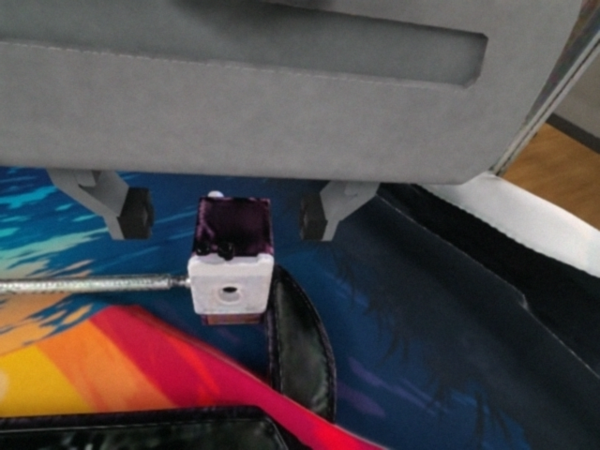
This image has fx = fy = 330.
What depth does the camera see the dark purple box seen at (234, 247) at?
(a) 4 in (b) 7 in (c) 30 in (d) 15 in
-> b
How long would a straight line from the spot at (83, 299) to the dark purple box seen at (234, 247) be?
(a) 3 in (b) 9 in (c) 1 in (d) 5 in
-> d
Compute the norm of the vector from the spot at (471, 229) to the spot at (141, 15).
(a) 30 in (b) 14 in
-> b
distance from camera to the spot at (557, 98)?
(a) 19 in (b) 31 in (c) 7 in (d) 12 in
-> d
Depth order question: does the spot at (141, 15) come after the spot at (255, 136) going away from the camera?
(a) No (b) Yes
-> a
Need to know the nearer one: the spot at (326, 60) or the spot at (590, 21).
(a) the spot at (590, 21) (b) the spot at (326, 60)
-> b
what's the real distance the spot at (326, 60) to the spot at (590, 21)
(a) 11 in (b) 22 in
-> a
